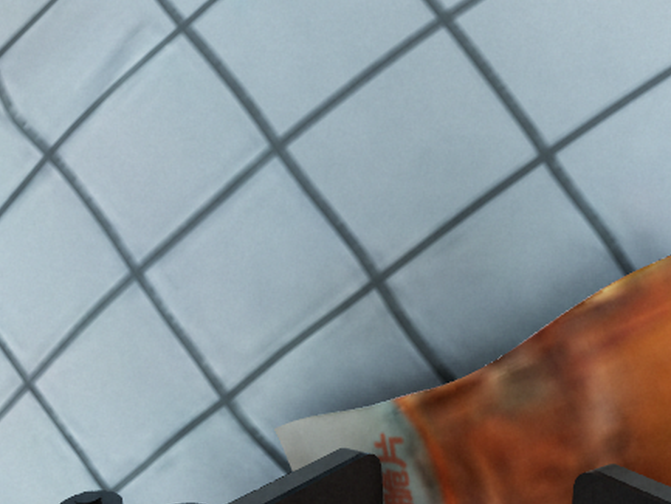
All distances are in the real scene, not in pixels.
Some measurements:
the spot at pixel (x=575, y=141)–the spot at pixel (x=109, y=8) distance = 5 inches
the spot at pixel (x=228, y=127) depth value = 7 inches
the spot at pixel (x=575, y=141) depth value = 6 inches
